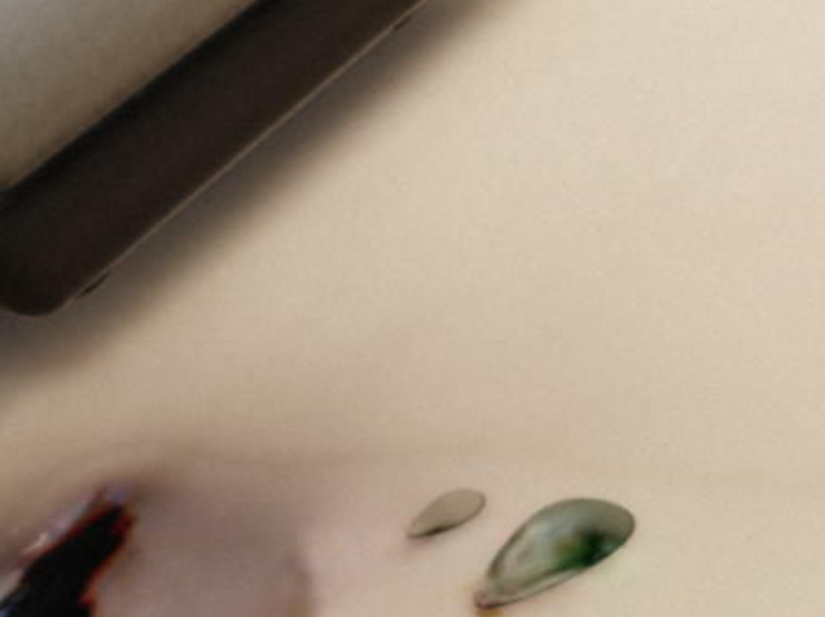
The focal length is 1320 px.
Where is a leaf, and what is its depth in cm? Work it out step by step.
Location: (557, 535)
Opposite edges: (476, 589), (620, 506)
Apparent size = √((620 − 476)² + (589 − 506)²) = 166 px
Physical size ≈ 6.5 cm
Depth = focal length × physical size ÷ apparent size = 1320 × 6.5 ÷ 166 = 51.7 cm
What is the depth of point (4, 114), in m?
0.672
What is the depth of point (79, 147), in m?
0.720
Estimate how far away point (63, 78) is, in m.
0.693
